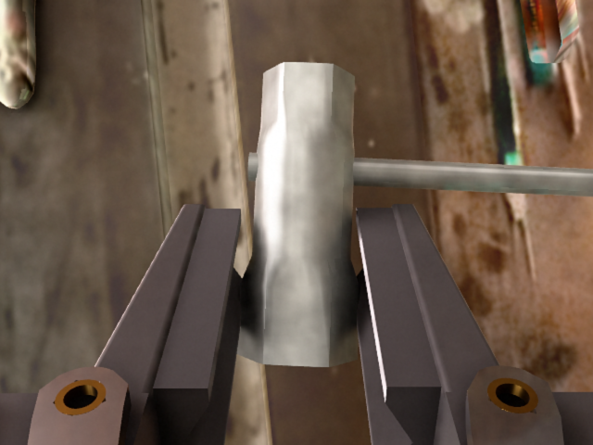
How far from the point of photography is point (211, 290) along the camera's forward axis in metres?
0.11

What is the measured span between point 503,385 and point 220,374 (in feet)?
0.17

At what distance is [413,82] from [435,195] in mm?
37

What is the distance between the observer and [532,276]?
200 mm

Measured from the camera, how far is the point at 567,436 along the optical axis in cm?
7.7

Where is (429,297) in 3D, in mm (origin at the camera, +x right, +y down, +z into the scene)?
(22, 12, 103)

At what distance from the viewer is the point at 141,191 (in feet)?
0.66

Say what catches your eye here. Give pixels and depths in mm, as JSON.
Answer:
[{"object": "paint brush", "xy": [17, 42], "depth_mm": 194}]

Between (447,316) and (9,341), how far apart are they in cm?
15.6

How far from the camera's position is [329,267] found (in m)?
0.12

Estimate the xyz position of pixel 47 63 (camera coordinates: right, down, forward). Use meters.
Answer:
(-0.080, -0.051, 0.203)

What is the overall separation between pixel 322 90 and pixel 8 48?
0.385ft

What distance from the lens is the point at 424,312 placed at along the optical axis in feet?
0.33

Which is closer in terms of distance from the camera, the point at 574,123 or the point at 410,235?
the point at 410,235

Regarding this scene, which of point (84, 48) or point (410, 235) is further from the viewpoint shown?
point (84, 48)

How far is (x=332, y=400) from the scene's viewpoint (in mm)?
199

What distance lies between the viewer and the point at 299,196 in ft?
0.41
